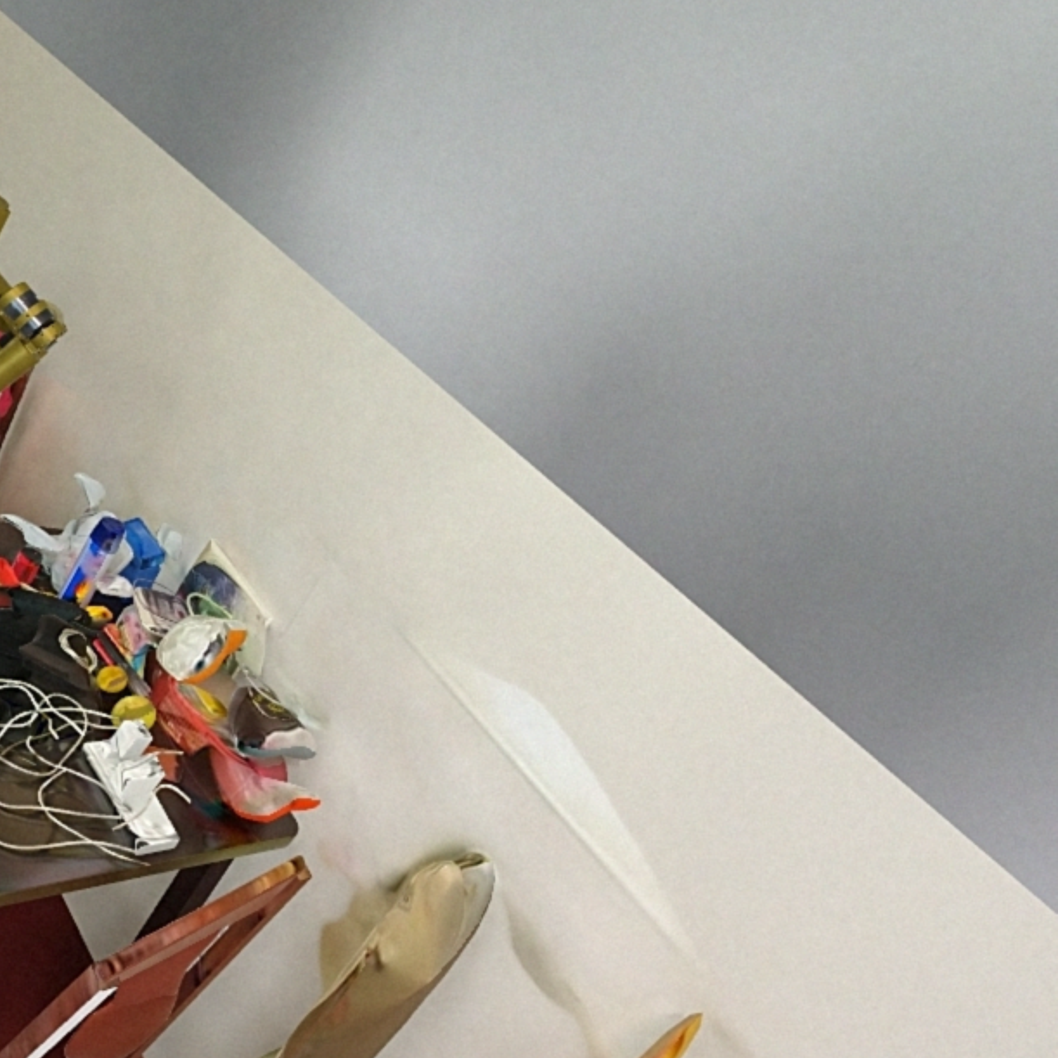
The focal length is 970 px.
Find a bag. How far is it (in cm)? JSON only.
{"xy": [257, 800], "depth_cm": 168.7}
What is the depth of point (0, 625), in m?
1.831
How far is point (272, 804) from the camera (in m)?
1.682
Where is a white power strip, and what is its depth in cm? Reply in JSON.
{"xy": [108, 767], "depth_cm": 163.4}
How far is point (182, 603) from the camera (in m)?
2.007
